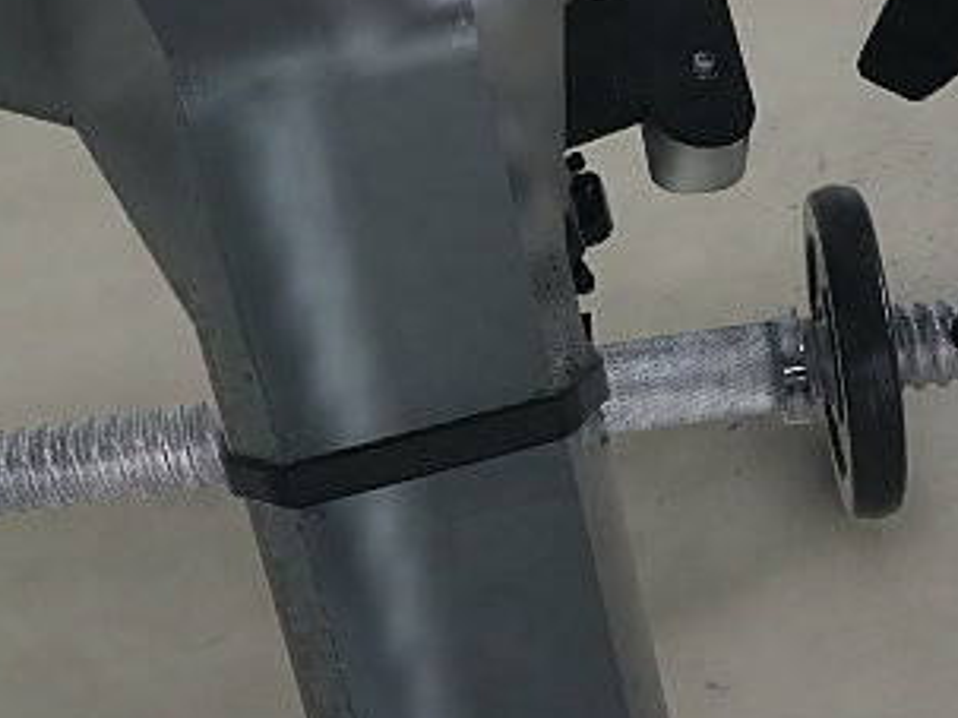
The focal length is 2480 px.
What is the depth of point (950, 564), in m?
0.69
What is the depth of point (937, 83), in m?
0.67
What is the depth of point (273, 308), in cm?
25.2
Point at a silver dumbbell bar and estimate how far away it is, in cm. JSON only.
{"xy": [71, 476], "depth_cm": 67.8}
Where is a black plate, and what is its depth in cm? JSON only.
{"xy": [845, 289], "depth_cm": 64.2}
